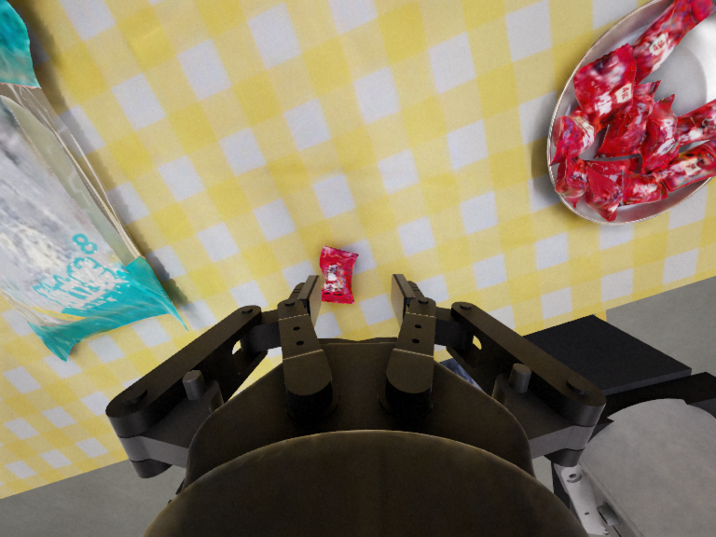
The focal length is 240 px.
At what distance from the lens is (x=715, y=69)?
0.16m

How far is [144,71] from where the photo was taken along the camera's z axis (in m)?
0.16

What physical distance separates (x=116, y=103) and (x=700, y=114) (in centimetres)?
41.1

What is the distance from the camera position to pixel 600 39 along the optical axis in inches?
5.76

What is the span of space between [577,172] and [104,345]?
437 millimetres

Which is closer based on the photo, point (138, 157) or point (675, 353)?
point (138, 157)

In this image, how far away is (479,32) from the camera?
159mm

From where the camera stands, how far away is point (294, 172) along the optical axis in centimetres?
18.6

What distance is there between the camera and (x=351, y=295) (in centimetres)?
20.9

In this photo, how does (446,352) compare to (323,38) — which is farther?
(446,352)

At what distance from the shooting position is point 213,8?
0.15 m

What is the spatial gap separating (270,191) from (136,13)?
13.2 cm

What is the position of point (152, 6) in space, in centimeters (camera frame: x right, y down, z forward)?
(-13.3, -16.9, 15.3)

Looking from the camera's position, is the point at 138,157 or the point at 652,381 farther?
the point at 652,381

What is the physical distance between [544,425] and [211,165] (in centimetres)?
23.9

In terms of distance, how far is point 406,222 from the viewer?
200 mm

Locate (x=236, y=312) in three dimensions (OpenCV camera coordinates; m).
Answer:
(-0.055, 0.020, 0.108)
